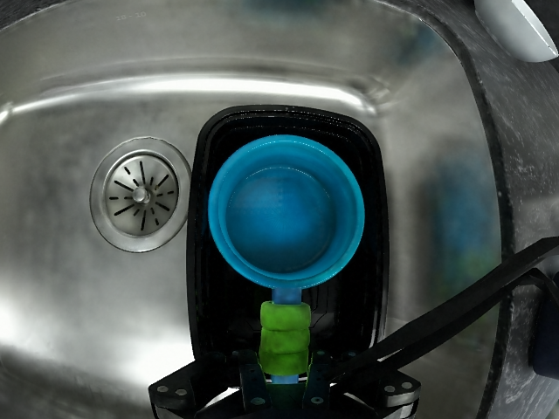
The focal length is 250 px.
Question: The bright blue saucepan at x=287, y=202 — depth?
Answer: 8.9 in.

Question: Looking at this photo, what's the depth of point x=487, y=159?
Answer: 5.2 in.

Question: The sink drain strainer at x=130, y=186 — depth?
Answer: 9.3 in.

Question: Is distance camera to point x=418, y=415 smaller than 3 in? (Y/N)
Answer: N.

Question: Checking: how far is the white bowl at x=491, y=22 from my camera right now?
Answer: 5.2 in.

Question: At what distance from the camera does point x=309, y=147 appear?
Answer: 7.8 in.

